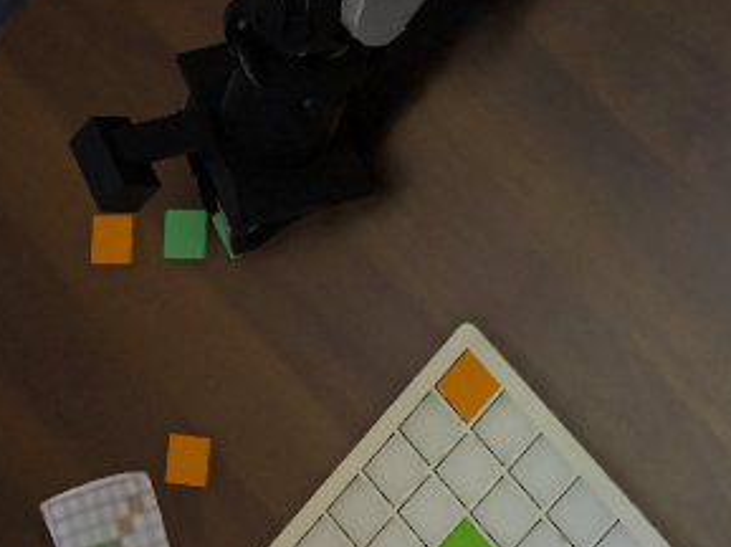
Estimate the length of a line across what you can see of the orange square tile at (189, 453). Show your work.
Actual size ≈ 2.5 cm
Edge pixels: (186, 483), (191, 435)
Size in the image = √((191 − 186)² + (483 − 435)²) = 48 px
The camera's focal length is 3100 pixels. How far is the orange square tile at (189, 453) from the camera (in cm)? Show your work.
Distance from the camera = focal length × actual size / size in the image = 3100 × 2.5 / 48 = 161.5 cm
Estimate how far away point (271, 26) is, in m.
1.438
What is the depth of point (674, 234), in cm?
149.6
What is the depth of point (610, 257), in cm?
151.5
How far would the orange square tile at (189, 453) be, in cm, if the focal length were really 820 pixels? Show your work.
Distance from the camera = focal length × actual size / size in the image = 820 × 2.5 / 48 = 42.7 cm
